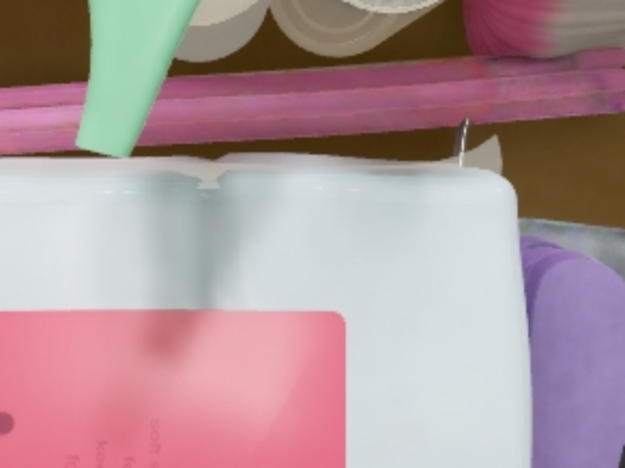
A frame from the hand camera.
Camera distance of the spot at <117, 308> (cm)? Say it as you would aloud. fifteen centimetres
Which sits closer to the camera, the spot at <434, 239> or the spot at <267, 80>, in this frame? the spot at <434, 239>
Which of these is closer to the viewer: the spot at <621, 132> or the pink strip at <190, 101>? the pink strip at <190, 101>
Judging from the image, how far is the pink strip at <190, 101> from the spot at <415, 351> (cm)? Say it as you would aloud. seven centimetres
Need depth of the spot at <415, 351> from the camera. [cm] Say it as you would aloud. fifteen centimetres
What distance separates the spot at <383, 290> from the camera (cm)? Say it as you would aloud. fifteen centimetres
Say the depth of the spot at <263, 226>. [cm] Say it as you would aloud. fifteen centimetres
